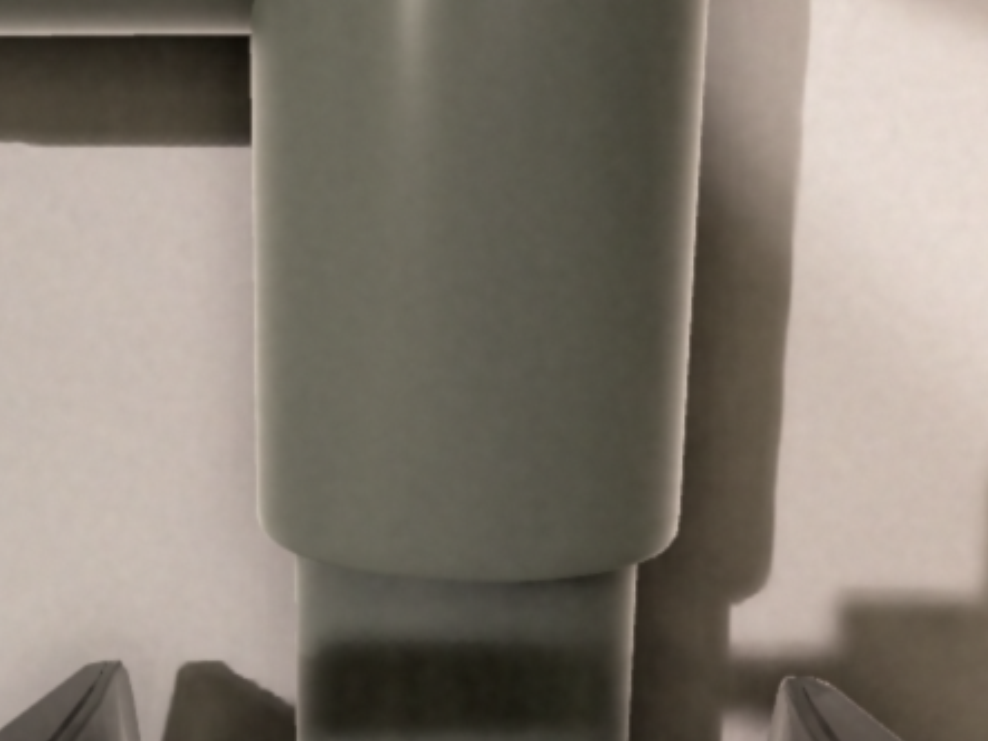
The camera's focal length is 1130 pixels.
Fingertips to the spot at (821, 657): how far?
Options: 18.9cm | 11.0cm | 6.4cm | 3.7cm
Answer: 3.7cm
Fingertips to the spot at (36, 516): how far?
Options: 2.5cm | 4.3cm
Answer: 4.3cm
